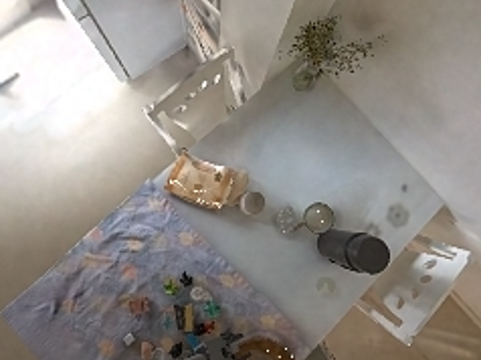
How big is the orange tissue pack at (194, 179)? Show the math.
Real size: about 20.8 cm
Opposite edges: (171, 171), (230, 191)
Size in pixels = sqrt((230 - 171)^2 + (191 - 171)^2) = 62 px
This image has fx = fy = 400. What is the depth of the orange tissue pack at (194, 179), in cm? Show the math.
Distance from the camera = focal length * real size / size in pixels = 400 * 20.8 / 62 = 134.2 cm
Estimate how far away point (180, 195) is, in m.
1.37
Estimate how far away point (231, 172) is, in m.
1.37
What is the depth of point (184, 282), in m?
1.32
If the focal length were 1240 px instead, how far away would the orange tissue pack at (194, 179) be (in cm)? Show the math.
Distance from the camera = focal length * real size / size in pixels = 1240 * 20.8 / 62 = 416.0 cm
